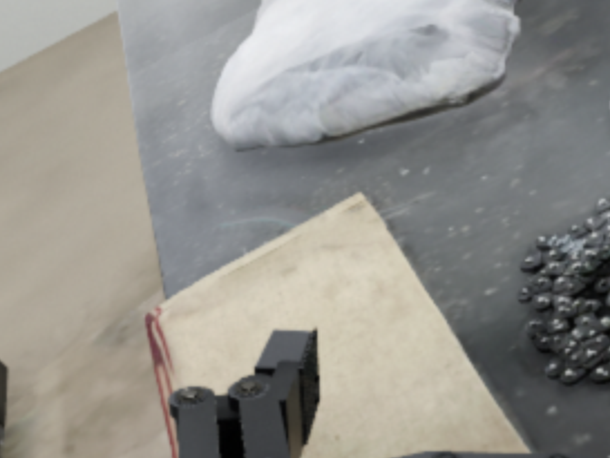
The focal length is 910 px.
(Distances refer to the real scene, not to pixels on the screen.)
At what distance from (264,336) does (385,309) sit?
77mm

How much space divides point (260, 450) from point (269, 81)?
55.1 centimetres

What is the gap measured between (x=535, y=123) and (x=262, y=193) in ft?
0.673

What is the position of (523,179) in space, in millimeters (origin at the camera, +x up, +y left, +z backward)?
(30, -129, -527)

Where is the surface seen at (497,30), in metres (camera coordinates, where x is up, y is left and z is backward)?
(0.122, -0.118, -0.555)

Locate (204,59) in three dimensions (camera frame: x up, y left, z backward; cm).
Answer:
(16.7, 9.6, -94.4)

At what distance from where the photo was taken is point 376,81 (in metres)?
0.570

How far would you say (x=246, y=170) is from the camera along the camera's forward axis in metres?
0.707

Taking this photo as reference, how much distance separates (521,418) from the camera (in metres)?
0.387

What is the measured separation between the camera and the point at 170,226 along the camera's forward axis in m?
0.693

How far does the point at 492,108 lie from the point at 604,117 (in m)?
0.091

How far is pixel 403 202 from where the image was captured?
1.871ft

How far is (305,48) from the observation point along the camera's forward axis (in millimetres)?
670

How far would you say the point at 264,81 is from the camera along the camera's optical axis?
68.0cm

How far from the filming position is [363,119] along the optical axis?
1.964ft

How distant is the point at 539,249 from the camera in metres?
0.469

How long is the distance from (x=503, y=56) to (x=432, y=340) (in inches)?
7.67

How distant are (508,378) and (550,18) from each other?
35.6 centimetres
